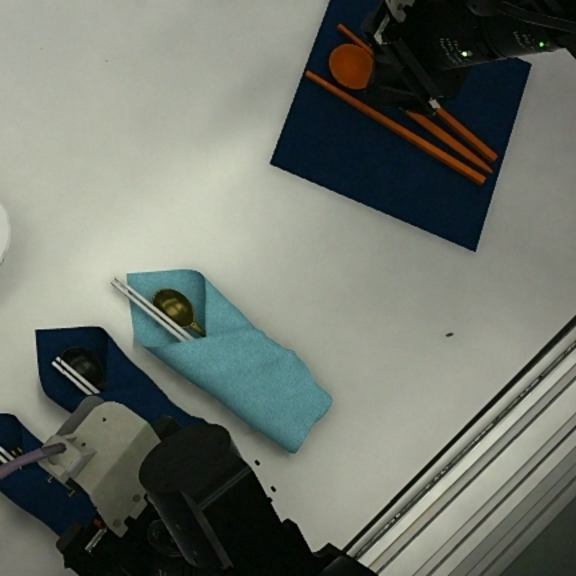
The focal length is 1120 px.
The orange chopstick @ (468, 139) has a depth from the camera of 101.6 cm.
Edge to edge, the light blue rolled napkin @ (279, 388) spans 7.2 cm.
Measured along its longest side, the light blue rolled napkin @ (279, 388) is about 19.7 cm.
